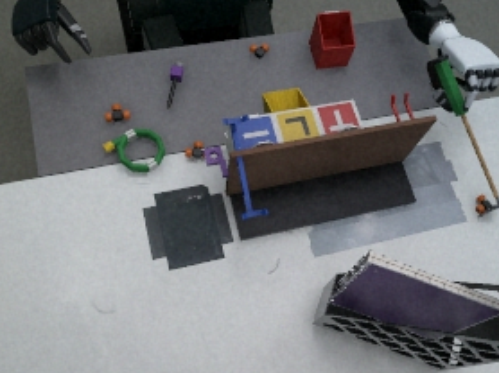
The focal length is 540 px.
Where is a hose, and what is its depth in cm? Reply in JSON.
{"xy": [131, 135], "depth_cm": 103.2}
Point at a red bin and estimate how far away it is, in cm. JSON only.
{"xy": [325, 34], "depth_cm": 118.3}
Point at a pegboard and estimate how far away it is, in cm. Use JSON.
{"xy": [332, 176], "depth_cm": 107.3}
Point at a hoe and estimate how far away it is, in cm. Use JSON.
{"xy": [447, 81], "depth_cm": 99.7}
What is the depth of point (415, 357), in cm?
93.7
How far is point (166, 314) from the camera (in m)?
0.941
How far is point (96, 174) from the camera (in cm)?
101.5
